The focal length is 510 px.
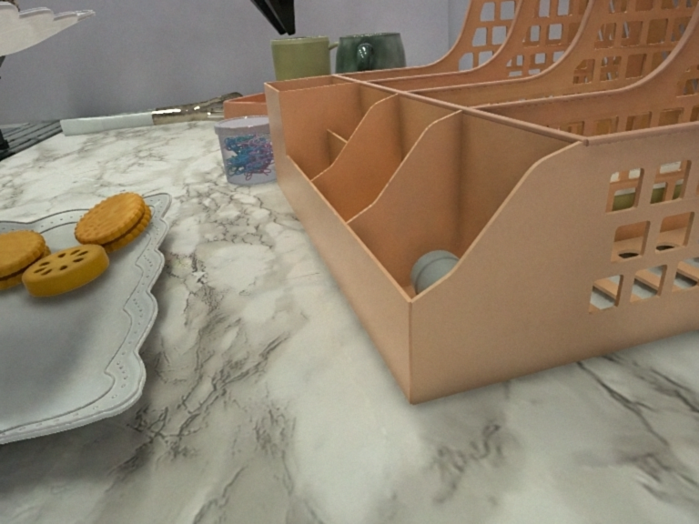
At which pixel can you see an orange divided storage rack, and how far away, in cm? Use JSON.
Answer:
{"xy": [386, 146], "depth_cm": 31.4}

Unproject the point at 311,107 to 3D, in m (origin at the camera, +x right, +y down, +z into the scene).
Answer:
(-0.028, -0.113, 0.371)

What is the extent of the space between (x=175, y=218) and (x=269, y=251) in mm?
117

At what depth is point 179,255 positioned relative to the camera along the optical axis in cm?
33.4

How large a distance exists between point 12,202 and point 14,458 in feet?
1.256

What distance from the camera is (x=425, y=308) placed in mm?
171

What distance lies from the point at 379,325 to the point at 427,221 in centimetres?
6.7

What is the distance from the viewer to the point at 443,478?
15.7 centimetres

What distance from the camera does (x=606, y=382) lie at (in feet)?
0.630

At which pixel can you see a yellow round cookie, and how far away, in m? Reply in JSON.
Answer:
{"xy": [88, 259], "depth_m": 0.286}

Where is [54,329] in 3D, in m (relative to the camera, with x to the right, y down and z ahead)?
(-0.146, 0.033, 0.249)

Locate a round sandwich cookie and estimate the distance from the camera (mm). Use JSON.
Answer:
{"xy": [117, 215], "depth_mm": 319}

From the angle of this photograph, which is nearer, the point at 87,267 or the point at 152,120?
the point at 87,267

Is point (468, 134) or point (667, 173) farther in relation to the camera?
point (667, 173)

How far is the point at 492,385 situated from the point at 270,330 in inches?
4.14

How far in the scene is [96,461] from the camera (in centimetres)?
17.3

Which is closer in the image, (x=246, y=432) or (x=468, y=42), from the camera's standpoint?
(x=246, y=432)

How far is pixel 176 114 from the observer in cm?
80.2

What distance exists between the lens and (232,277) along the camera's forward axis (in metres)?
0.298

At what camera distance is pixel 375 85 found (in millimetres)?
342
